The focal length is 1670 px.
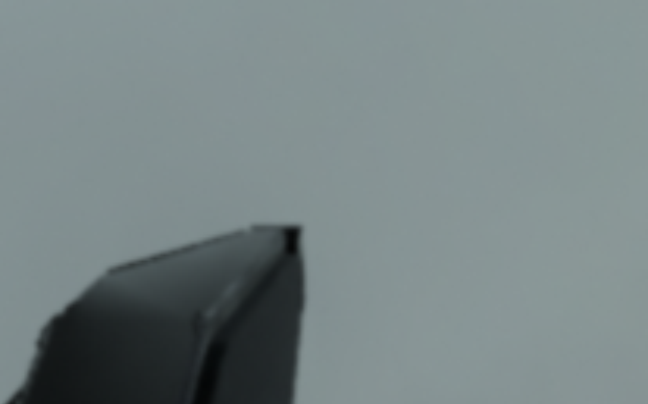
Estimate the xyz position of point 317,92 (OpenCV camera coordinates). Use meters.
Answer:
(-0.001, -0.013, 0.200)

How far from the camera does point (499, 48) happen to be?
20.1cm

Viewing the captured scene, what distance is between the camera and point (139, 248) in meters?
0.193

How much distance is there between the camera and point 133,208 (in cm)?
19.5

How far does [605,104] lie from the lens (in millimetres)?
198

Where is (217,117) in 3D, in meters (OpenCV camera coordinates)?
(-0.013, -0.010, 0.199)

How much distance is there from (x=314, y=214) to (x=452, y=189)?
0.64 inches

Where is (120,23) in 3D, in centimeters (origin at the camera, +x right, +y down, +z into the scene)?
(-2.5, -2.2, 20.4)

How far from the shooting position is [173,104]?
0.200 metres

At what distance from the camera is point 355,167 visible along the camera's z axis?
19.6cm

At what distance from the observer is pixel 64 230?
19.4 centimetres

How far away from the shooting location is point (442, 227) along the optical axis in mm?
193

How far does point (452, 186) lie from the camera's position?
0.195 meters
